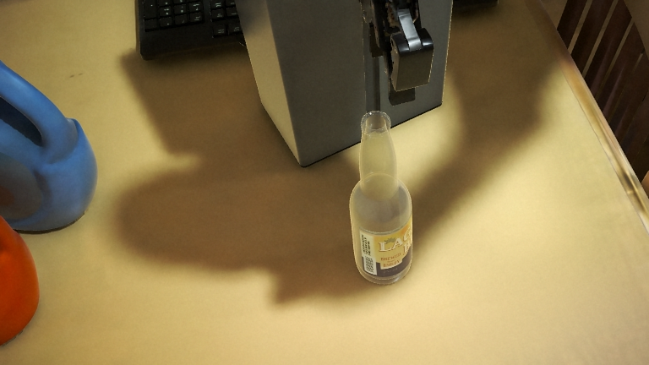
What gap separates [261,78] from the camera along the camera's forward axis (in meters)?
1.168

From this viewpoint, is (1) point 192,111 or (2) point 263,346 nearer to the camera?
(2) point 263,346

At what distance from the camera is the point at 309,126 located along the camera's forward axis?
1130 millimetres

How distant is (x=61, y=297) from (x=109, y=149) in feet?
0.658

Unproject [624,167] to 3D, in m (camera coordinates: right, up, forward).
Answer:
(0.333, 0.016, 1.155)

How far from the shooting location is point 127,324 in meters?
1.088

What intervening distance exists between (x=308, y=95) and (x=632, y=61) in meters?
0.431

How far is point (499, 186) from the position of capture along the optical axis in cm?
115.3

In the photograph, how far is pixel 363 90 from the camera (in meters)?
1.128

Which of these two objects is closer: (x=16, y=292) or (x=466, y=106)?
(x=16, y=292)

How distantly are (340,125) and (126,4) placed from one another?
15.26 inches

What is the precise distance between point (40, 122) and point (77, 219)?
0.171m

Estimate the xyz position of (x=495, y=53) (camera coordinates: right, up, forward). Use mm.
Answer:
(209, 157, 1266)

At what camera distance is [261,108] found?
1.244 metres

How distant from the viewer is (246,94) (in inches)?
49.57

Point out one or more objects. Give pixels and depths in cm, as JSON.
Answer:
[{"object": "glass bottle", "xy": [385, 228], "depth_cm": 100.0}]

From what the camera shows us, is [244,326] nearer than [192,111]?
Yes

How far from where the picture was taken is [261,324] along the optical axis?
107.5 cm
